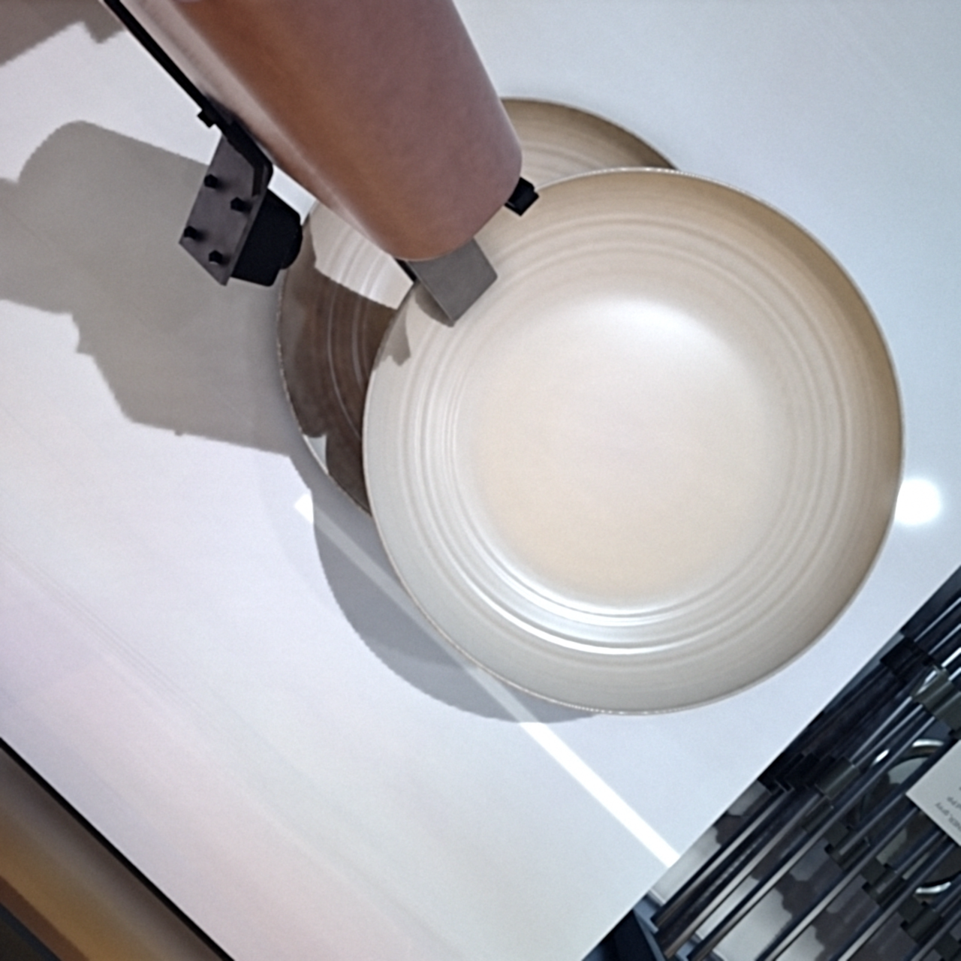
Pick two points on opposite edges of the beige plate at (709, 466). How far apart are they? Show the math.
Real span ≈ 19.6 cm
Edges: (426, 619), (846, 269)
Span in the image = √((846 - 426)² + (619 - 269)²) = 547 px
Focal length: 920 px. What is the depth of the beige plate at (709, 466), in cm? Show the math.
Distance = focal length × real span / span in the image = 920 × 19.6 / 547 = 33.0 cm
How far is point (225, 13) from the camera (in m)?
0.16
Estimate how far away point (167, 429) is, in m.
0.40
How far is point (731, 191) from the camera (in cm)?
32.2
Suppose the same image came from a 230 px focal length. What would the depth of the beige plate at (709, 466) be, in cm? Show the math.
Distance = focal length × real span / span in the image = 230 × 19.6 / 547 = 8.2 cm
